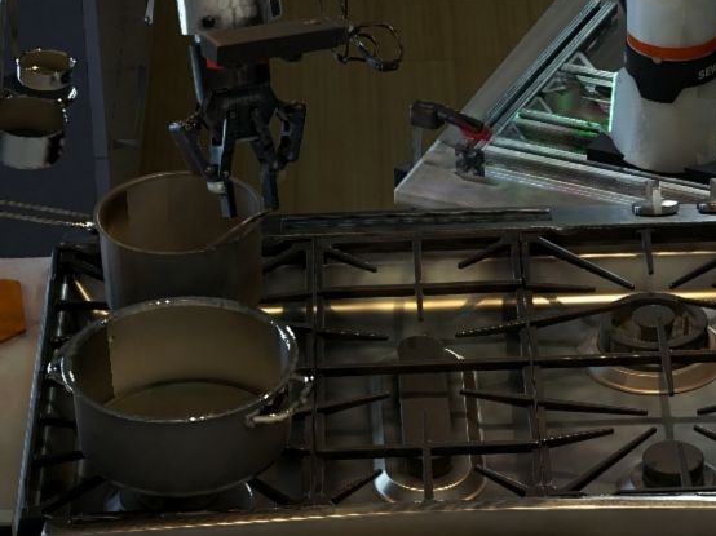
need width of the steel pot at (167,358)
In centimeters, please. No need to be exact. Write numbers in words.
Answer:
twenty-two centimetres
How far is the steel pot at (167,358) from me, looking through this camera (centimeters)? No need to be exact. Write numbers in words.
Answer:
three hundred thirty-one centimetres
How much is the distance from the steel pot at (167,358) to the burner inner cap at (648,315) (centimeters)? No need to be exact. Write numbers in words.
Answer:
fifty-one centimetres
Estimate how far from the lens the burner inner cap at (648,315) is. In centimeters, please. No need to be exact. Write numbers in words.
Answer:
three hundred forty-eight centimetres
